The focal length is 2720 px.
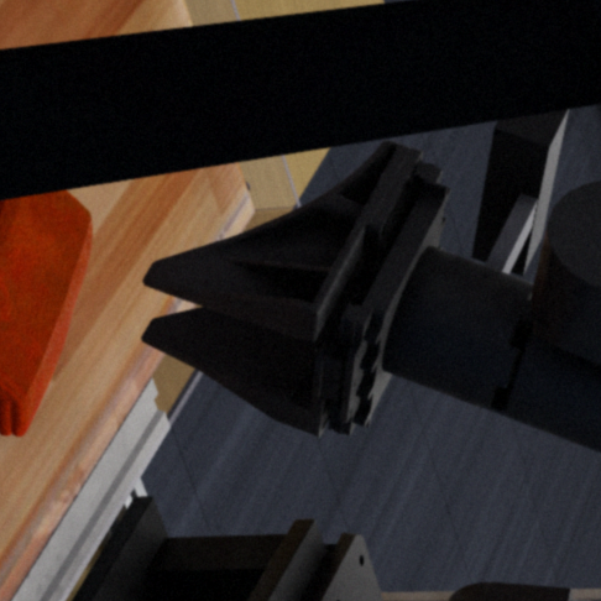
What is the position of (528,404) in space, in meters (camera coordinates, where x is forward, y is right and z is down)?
(1.125, 0.094, 0.043)

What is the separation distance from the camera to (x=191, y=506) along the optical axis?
2.64m

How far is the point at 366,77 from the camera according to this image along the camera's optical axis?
0.93m

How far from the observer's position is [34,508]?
1206 mm

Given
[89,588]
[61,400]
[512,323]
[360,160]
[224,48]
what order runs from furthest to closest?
[360,160] → [89,588] → [61,400] → [512,323] → [224,48]

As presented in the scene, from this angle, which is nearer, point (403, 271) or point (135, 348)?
point (403, 271)

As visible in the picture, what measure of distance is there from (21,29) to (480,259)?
0.759 ft

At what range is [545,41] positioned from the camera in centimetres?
89.5

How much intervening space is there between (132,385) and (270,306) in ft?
0.68

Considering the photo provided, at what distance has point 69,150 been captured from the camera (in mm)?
983

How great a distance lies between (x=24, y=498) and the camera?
1.20 metres

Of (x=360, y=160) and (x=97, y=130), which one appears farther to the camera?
(x=360, y=160)

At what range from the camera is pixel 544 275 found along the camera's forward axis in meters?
1.08

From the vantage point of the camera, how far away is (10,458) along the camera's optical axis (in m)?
1.19

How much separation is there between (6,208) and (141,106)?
229 mm

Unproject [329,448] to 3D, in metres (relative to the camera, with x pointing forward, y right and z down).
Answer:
(2.943, 0.032, 0.160)

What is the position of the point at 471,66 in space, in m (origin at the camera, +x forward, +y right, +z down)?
(0.909, 0.057, -0.078)

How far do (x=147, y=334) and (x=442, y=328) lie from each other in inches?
5.12

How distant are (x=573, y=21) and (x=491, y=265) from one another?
28.4 cm

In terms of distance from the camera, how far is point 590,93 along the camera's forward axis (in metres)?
0.90

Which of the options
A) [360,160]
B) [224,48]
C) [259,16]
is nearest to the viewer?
[224,48]

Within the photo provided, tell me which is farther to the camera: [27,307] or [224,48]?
[27,307]

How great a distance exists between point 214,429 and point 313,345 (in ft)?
5.02
